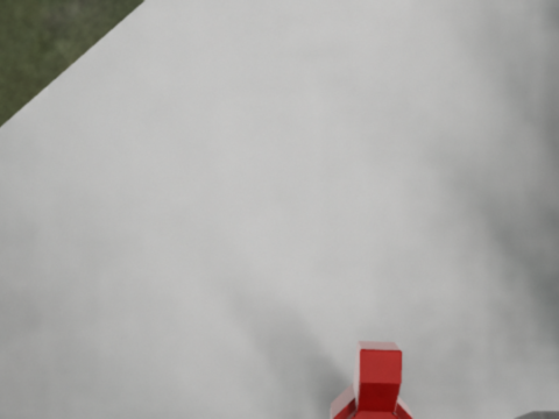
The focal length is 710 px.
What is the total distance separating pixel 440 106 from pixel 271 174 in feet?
0.180

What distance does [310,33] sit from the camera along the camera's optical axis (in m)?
0.216

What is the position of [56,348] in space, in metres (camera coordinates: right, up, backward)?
(-0.066, -0.041, -0.214)

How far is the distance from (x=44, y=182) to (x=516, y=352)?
15.0cm

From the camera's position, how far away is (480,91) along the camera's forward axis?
0.211 meters

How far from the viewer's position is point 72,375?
213 mm

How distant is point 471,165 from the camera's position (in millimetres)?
210

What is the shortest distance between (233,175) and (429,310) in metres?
0.071

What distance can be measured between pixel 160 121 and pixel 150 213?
0.092 ft

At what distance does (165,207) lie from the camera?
215 mm

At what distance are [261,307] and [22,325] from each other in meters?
0.071

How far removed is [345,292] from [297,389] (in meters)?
0.032

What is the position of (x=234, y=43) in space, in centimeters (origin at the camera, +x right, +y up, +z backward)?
(-1.4, 5.1, -21.7)

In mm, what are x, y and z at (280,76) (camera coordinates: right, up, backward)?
(0, 40, -215)

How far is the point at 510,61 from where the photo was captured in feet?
0.693

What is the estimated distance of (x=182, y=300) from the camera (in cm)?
21.3

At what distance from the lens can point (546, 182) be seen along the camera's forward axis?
0.208 m

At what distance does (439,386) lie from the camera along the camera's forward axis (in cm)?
20.6
